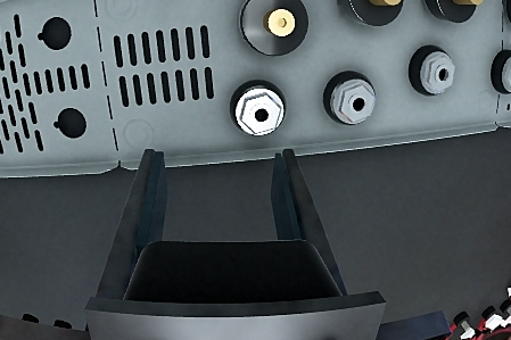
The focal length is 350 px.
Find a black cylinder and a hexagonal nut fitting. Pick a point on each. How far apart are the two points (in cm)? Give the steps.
Black cylinder: at (279, 28), depth ≈ 14.0 cm
Hexagonal nut fitting: at (263, 90), depth ≈ 17.0 cm
Difference across the image ≈ 2.3 cm
Depth difference = 17.0 − 14.0 = 3.0 cm
Straight-line distance = √(difference across the image² + depth difference²) = √(2.3² + 3.0²) = 3.8 cm
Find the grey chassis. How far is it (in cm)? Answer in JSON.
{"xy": [232, 63], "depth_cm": 17.6}
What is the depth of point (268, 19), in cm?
14.1
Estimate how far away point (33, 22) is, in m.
0.17
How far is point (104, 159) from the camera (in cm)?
19.2
